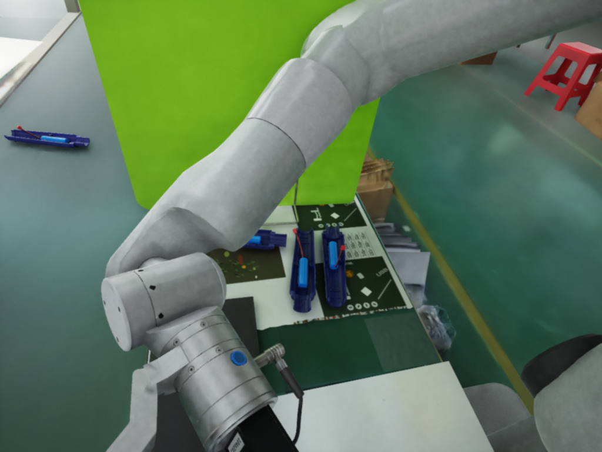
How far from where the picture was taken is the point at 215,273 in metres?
0.302

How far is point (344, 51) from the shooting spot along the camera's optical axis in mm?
357

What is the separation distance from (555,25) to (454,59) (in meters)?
0.083

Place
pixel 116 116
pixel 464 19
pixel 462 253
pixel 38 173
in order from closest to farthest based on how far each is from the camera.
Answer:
pixel 464 19
pixel 116 116
pixel 38 173
pixel 462 253

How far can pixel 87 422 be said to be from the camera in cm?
39.8

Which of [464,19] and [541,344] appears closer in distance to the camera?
[464,19]

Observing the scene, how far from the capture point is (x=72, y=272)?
1.777ft

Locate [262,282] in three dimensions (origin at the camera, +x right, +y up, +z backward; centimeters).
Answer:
(-5.9, -8.7, -55.2)

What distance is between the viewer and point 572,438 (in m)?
0.333

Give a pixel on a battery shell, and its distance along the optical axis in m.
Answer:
(299, 278), 0.544 m

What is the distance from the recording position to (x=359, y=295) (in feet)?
1.807

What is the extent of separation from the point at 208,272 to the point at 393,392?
29.7 cm

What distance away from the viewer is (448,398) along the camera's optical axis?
1.471 feet

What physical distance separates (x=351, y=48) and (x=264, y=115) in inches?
4.72

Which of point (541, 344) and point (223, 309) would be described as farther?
point (541, 344)

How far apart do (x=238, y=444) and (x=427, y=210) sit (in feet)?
6.118

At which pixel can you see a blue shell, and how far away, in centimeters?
(20, 135), 78.1 centimeters

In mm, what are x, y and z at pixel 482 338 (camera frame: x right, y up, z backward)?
(705, -436, -1387)

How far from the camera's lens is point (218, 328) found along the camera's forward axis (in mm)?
264
